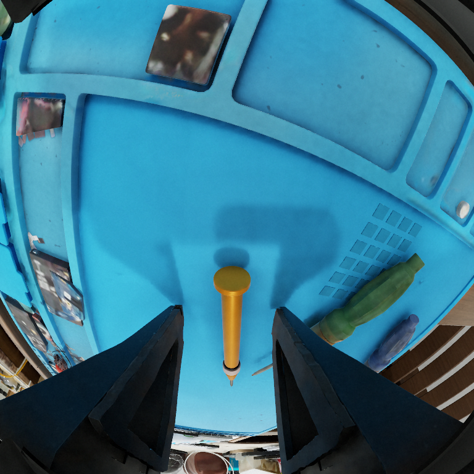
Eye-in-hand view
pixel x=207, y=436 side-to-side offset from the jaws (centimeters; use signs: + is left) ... 4.8
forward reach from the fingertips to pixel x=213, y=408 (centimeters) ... 3.0
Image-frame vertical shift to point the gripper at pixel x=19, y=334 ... down
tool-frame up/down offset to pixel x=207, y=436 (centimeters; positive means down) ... 36.7
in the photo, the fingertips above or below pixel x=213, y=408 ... above
